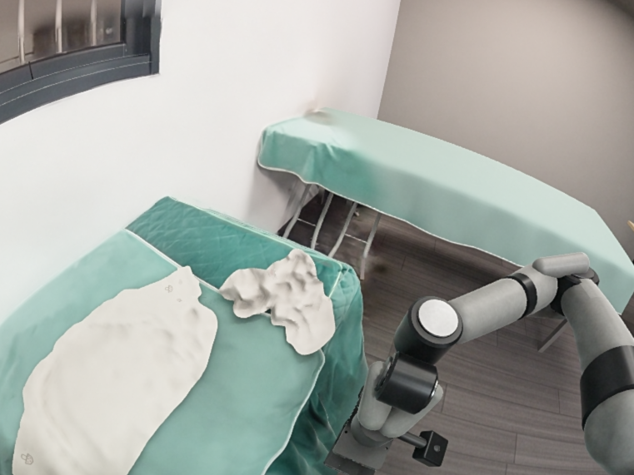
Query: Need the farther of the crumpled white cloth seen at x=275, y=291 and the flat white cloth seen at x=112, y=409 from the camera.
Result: The crumpled white cloth.
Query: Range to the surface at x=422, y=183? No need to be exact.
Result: 101 centimetres.
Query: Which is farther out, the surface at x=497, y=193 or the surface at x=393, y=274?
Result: The surface at x=393, y=274.
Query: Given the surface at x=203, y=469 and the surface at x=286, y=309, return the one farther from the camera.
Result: The surface at x=286, y=309.
